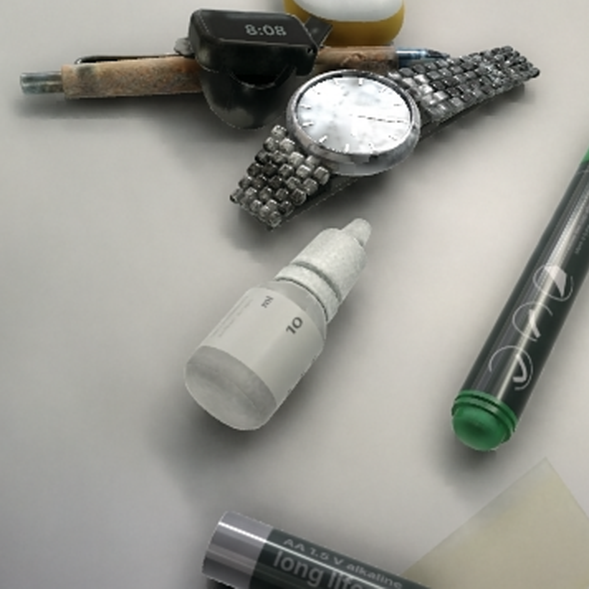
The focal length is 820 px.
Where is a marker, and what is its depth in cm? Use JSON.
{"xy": [546, 275], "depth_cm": 21.3}
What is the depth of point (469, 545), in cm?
18.5
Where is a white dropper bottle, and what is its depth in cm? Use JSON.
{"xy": [258, 346], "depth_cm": 18.4}
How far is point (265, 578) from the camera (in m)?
0.165
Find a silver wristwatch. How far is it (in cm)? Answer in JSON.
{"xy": [341, 116], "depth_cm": 24.0}
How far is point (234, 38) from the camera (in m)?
0.239
